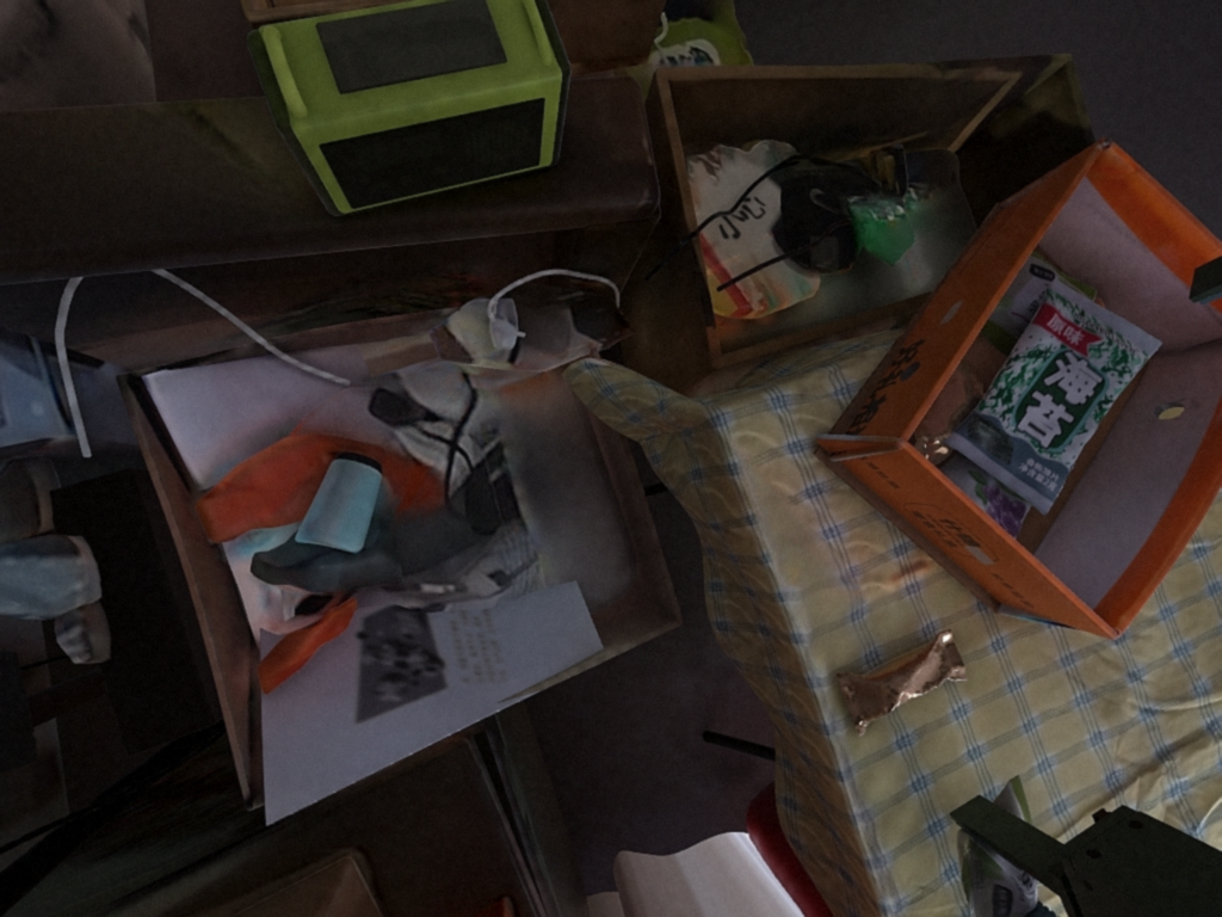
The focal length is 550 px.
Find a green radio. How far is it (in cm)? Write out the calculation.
Pixel: (473, 100)
Edges: (275, 125), (570, 76)
Span in pixels = √((570 - 275)² + (125 - 76)²) = 299 px
Actual span ≈ 15.2 cm
Depth = focal length × actual span / span in pixels = 550 × 15.2 / 299 = 28.0 cm
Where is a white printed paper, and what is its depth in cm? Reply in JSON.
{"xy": [350, 728], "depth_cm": 42.2}
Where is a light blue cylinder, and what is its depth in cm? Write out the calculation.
Pixel: (319, 481)
Edges: (286, 437), (304, 589)
Span in pixels = √((304 - 286)² + (589 - 437)²) = 153 px
Actual span ≈ 12.8 cm
Depth = focal length × actual span / span in pixels = 550 × 12.8 / 153 = 46.0 cm
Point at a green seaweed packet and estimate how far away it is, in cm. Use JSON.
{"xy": [1069, 398], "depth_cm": 36.4}
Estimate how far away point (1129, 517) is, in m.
0.36
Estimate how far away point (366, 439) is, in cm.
49.5
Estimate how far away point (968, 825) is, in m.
0.33
